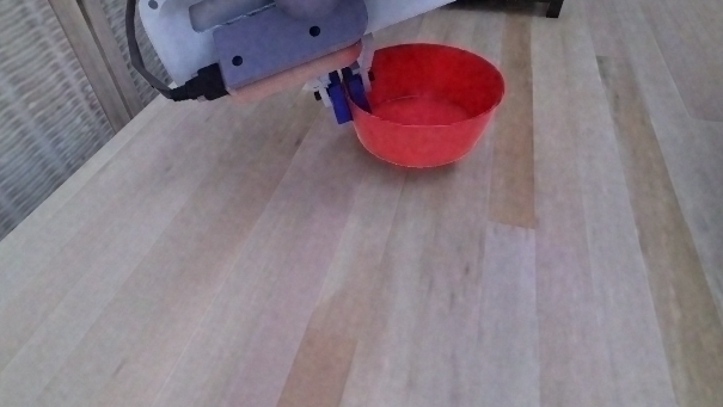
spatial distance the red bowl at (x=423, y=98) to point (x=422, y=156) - 9.7 cm
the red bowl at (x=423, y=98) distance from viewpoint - 37.8 cm
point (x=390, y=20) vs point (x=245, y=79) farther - point (x=390, y=20)
